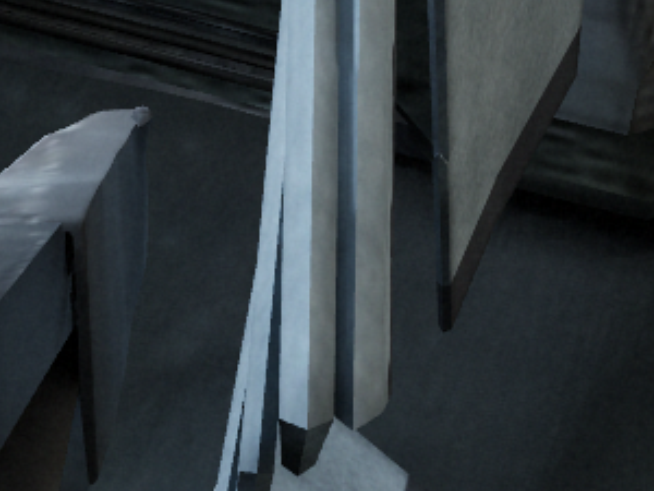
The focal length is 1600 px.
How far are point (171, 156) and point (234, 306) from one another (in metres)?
0.096

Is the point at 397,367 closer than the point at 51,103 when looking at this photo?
Yes

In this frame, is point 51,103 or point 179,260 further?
point 51,103

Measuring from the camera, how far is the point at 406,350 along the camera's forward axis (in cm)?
57.9

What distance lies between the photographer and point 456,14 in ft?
1.193

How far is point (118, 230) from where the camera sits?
0.139m

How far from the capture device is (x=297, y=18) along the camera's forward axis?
122 mm

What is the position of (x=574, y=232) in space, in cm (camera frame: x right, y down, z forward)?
(9.9, -0.5, 63.6)

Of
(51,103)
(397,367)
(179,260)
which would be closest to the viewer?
(397,367)

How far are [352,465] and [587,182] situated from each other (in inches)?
7.77

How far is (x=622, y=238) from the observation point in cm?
63.4

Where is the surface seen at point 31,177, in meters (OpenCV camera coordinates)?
(-0.024, -0.006, 0.133)

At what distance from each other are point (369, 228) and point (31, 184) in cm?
2.8

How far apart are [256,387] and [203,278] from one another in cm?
41.8

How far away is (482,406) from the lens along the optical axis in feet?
1.834

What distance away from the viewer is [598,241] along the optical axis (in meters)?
0.632

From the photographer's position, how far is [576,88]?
62.9 centimetres

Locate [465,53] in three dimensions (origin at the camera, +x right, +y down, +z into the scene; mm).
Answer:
(33, -46, 383)

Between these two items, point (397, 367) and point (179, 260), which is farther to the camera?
point (179, 260)

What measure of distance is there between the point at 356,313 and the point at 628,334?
0.484m

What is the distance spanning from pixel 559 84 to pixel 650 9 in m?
0.120

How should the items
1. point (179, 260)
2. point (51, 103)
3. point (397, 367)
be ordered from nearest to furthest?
point (397, 367), point (179, 260), point (51, 103)

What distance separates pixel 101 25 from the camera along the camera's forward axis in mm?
713
